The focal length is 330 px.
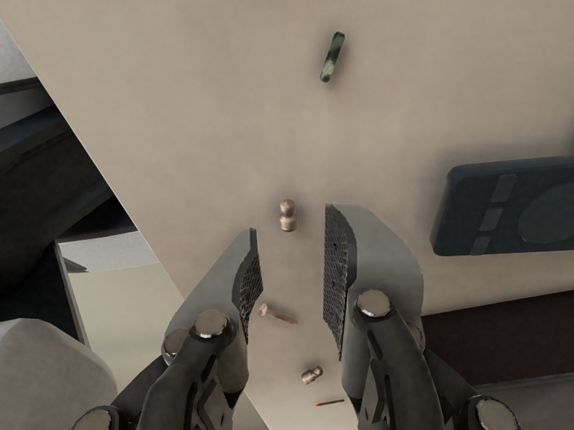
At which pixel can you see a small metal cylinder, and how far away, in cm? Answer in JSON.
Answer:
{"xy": [289, 224], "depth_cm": 13.9}

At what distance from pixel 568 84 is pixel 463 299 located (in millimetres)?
123

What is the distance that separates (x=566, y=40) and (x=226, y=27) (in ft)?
0.348

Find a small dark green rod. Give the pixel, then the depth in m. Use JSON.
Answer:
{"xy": [326, 78], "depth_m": 0.105}

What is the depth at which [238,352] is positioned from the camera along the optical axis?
0.089 metres

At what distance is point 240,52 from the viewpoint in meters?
0.104

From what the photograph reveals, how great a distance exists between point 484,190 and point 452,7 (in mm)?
59

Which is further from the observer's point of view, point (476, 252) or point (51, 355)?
point (51, 355)

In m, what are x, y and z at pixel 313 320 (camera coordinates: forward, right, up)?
(0.204, 0.016, -0.066)

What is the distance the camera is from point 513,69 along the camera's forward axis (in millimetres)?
107

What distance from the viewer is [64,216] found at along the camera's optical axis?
0.592 m

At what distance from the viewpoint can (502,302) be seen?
0.624ft

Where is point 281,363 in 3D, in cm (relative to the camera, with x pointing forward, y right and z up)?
(24.0, -0.4, -10.8)

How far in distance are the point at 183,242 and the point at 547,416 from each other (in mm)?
261

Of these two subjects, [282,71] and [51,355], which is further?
[51,355]

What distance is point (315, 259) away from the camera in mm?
167

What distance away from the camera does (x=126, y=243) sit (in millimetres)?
708

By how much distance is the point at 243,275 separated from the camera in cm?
10.4

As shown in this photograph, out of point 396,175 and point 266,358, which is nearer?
point 396,175
